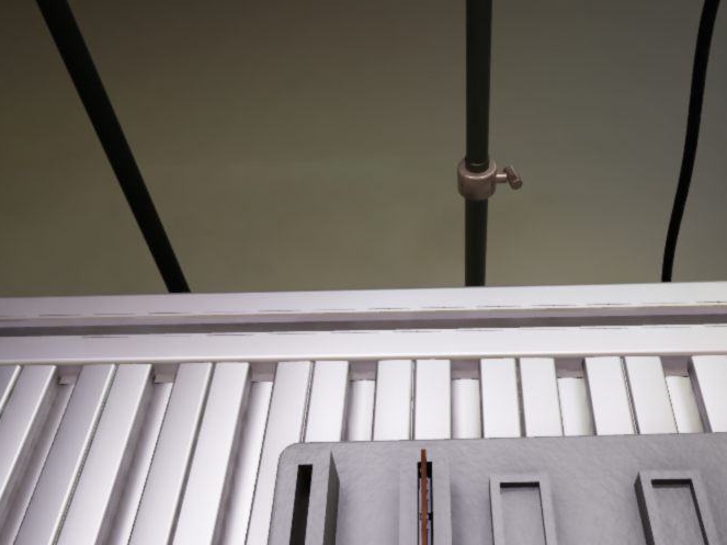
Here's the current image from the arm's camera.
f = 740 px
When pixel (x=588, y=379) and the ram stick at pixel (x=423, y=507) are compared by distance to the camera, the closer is the ram stick at pixel (x=423, y=507).
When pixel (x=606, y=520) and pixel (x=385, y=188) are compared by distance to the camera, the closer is pixel (x=606, y=520).
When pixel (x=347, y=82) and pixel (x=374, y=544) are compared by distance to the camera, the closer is pixel (x=374, y=544).
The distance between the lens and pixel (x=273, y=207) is 1634 mm.
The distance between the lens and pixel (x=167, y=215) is 1653 mm.
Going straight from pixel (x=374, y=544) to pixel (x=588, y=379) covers 102 mm.
